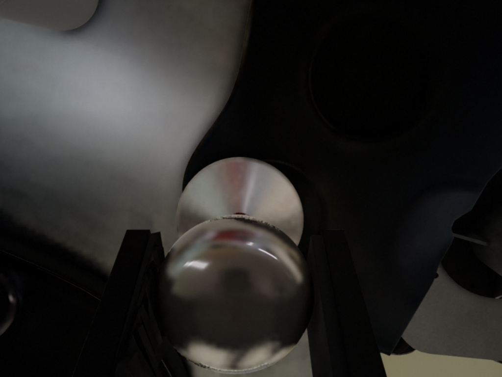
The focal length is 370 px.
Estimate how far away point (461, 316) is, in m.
0.72
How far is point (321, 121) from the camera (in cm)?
19.1
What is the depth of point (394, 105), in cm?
19.2
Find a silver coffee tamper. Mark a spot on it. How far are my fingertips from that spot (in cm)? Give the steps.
Where the fingertips would meet: pixel (236, 262), depth ≈ 11.3 cm
Silver coffee tamper: pixel (265, 284), depth ≈ 9.0 cm
Forward = object depth - fingertip depth = 9.0 - 11.3 = -2.3 cm
Right of the fingertips ≈ 0.8 cm
Down from the fingertips ≈ 0.1 cm
Total distance = sqrt(forward^2 + right^2 + down^2) = sqrt((-2.3)^2 + 0.8^2 + 0.1^2) = 2.4 cm
